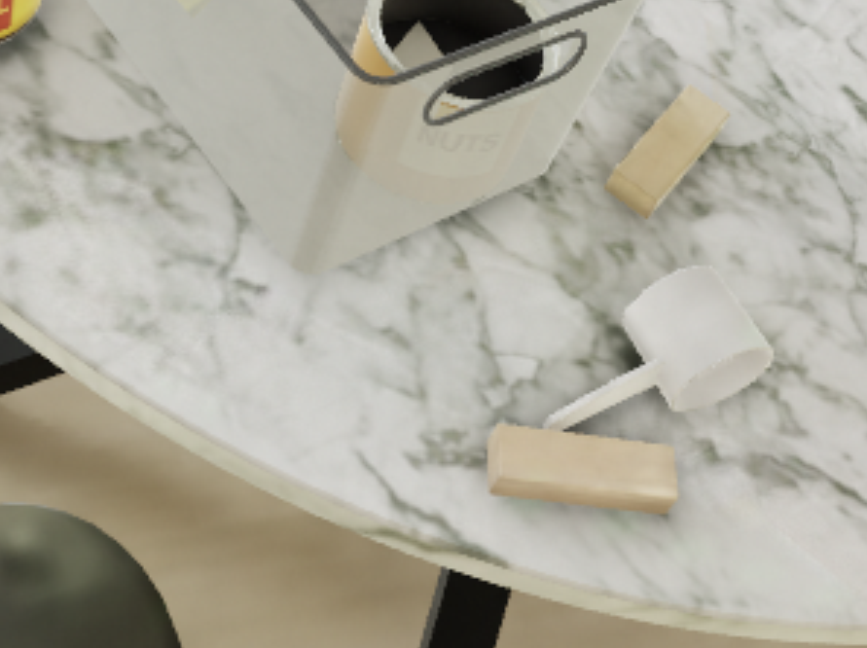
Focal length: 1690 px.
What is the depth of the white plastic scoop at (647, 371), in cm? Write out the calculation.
Physical span: about 8.4 cm
Edges: (576, 422), (741, 305)
Span in pixels = sqrt((741 - 576)^2 + (422 - 305)^2) = 202 px
Distance from the camera = focal length * physical span / span in pixels = 1690 * 8.4 / 202 = 70.3 cm
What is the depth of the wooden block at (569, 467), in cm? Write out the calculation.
Physical span: about 7.7 cm
Edges: (488, 458), (676, 480)
Span in pixels = sqrt((676 - 488)^2 + (480 - 458)^2) = 189 px
Distance from the camera = focal length * physical span / span in pixels = 1690 * 7.7 / 189 = 68.9 cm
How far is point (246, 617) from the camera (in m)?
1.42
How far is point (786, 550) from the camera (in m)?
0.70
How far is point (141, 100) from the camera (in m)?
0.71
